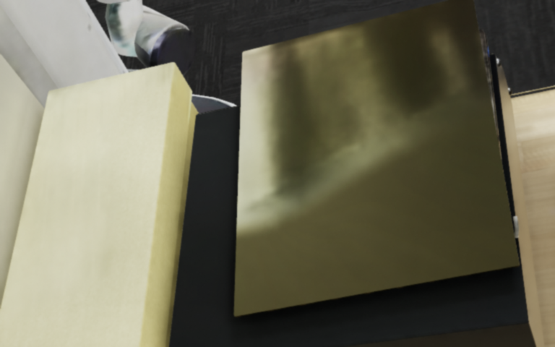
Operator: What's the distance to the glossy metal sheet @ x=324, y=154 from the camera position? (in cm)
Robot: 96.4 cm
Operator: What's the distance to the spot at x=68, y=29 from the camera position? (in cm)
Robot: 138.0 cm
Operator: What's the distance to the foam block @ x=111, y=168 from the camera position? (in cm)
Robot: 107.0 cm
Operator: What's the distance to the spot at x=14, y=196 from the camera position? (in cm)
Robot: 110.5 cm
